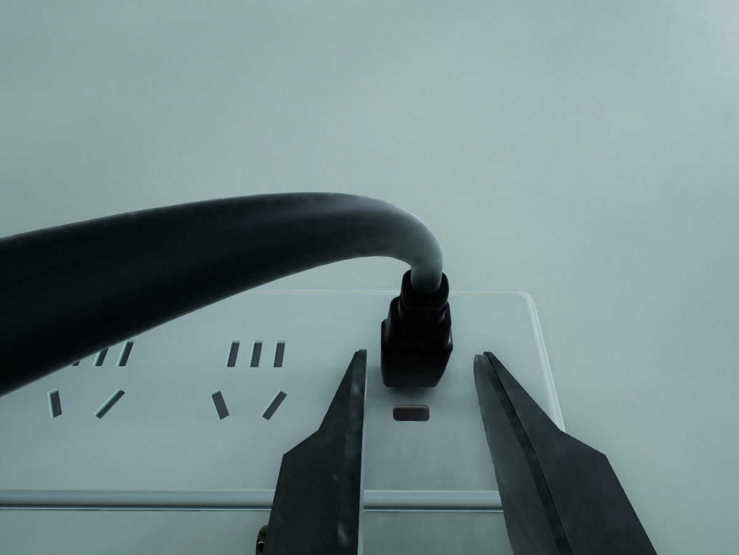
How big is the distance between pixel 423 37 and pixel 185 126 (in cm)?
12.9

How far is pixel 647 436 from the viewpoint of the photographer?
11.1 centimetres

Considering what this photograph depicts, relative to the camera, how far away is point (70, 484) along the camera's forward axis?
0.335 feet

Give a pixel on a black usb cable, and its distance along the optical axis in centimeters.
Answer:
[142,274], 1.8 centimeters

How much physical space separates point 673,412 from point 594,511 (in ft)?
0.240

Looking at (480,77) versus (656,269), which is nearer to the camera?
(656,269)

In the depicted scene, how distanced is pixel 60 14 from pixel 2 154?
0.120 m

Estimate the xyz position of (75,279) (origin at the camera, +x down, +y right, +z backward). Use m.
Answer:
(0.000, -0.011, -0.016)

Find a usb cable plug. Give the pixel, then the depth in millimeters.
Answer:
[422,337], 89 millimeters

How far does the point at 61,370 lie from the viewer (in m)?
0.118

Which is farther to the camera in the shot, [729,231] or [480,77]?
[480,77]

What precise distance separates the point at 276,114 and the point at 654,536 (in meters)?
0.189

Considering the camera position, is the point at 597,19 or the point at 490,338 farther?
the point at 597,19

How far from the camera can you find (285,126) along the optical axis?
0.185m

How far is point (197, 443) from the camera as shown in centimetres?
10.7

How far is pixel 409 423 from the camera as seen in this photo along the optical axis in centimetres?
11.0

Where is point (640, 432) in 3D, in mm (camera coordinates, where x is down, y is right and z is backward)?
(40, 70, -111)

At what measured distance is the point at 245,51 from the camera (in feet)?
0.721

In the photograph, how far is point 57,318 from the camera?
0.016m
